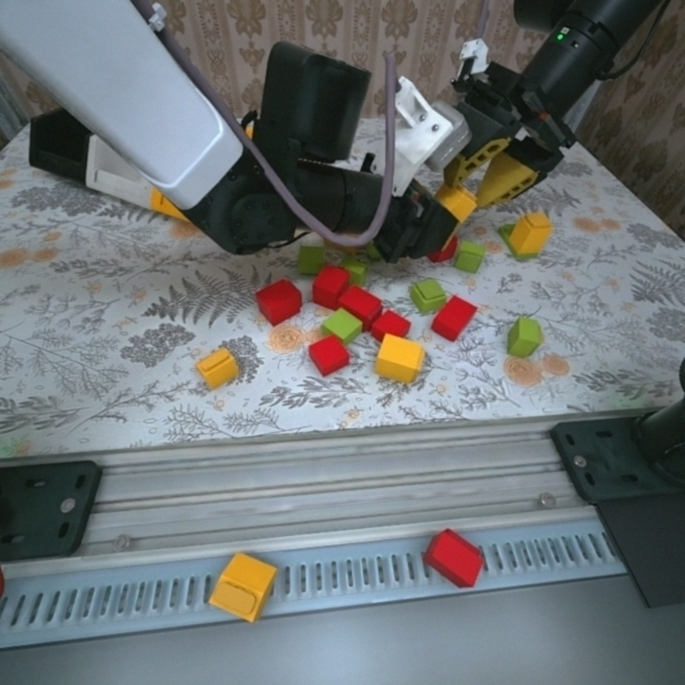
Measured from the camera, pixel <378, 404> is 348 mm away.
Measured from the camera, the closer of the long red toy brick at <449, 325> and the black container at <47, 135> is the long red toy brick.
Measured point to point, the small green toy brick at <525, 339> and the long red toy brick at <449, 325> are 78 mm apart.
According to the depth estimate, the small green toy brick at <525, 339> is 363 mm from the camera.
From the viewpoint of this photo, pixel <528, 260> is 488 mm away.
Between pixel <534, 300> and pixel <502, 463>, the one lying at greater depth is pixel <534, 300>.
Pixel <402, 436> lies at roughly 331 mm from the camera.
